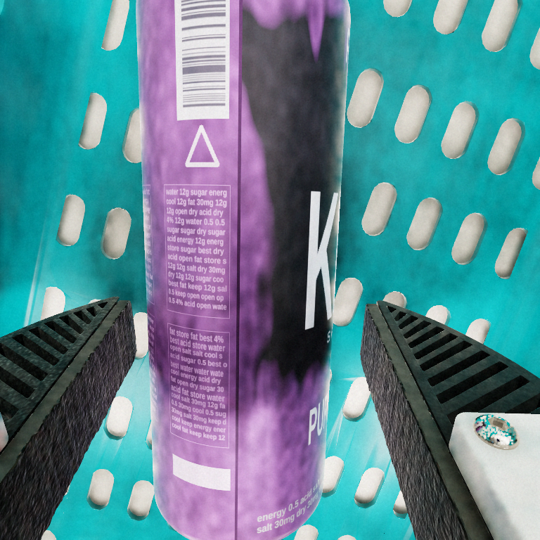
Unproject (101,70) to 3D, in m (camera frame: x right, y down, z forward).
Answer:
(-0.059, -0.070, 0.130)

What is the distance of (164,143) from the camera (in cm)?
8.5

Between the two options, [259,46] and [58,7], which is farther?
[58,7]

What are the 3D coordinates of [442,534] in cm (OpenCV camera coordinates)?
(2.9, 4.5, 6.3)

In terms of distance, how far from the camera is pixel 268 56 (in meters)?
0.078

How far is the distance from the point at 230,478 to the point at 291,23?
108 millimetres

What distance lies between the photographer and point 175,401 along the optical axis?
0.315 ft

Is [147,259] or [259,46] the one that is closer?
[259,46]

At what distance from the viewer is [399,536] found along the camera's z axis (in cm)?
16.3

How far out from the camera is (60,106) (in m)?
0.130

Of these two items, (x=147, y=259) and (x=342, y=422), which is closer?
(x=147, y=259)

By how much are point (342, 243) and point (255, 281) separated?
0.211 feet

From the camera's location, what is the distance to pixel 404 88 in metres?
0.131

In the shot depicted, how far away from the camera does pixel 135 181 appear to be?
0.451 ft

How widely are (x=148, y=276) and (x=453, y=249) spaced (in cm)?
11.3

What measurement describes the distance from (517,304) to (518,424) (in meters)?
0.093

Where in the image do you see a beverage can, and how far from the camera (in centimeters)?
[219, 347], 8.9 centimeters

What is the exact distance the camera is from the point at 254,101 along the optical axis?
7.9 centimetres
